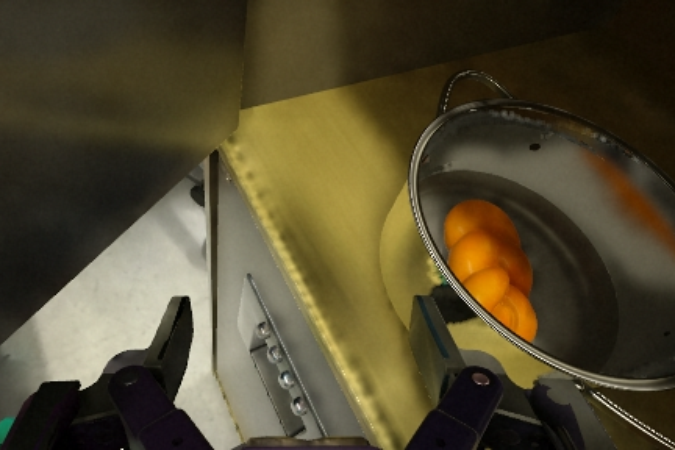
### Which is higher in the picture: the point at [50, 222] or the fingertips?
the point at [50, 222]

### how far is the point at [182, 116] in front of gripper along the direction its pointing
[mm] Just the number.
38

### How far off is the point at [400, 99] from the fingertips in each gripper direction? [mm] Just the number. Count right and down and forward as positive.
[69, -59, 142]

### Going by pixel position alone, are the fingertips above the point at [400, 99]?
no

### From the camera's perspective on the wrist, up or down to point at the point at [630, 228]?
up

